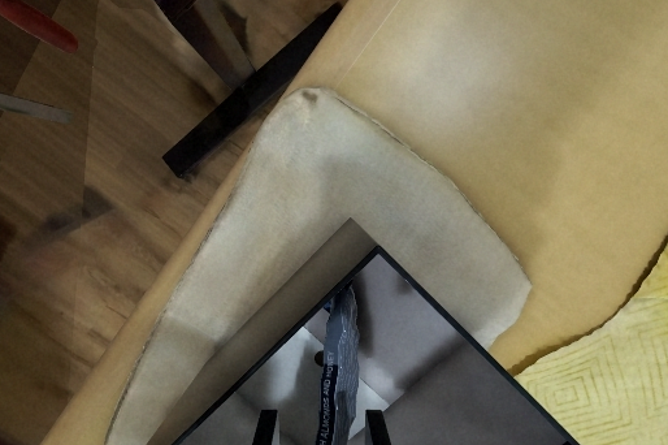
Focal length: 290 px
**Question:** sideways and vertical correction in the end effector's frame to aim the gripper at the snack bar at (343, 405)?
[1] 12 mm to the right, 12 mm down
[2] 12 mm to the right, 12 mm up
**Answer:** [1] 12 mm to the right, 12 mm down

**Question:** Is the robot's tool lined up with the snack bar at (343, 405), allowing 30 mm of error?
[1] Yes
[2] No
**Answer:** [1] Yes

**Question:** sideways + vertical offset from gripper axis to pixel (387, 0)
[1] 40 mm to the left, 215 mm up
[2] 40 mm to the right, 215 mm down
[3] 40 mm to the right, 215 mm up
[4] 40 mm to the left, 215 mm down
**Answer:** [3] 40 mm to the right, 215 mm up

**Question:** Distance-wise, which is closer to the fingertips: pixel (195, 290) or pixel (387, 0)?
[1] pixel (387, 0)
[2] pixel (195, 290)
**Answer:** [2] pixel (195, 290)

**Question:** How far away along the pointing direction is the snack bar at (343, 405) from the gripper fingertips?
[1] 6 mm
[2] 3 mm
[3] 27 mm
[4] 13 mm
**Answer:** [3] 27 mm

